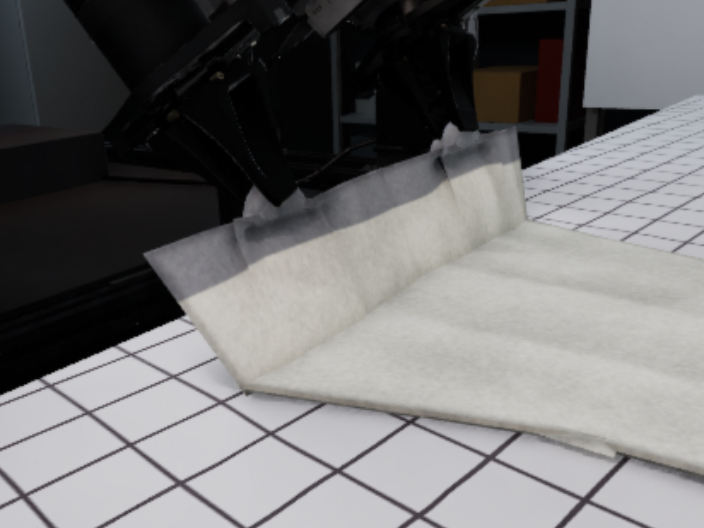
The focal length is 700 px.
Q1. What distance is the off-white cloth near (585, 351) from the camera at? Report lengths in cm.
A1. about 37.1 cm

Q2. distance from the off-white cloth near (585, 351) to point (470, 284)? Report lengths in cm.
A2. about 10.6 cm

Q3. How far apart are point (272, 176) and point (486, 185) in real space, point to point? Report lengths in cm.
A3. about 22.7 cm

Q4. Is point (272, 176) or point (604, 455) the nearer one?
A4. point (604, 455)

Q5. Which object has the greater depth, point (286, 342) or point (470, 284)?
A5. point (470, 284)

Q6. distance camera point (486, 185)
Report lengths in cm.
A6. about 54.8 cm

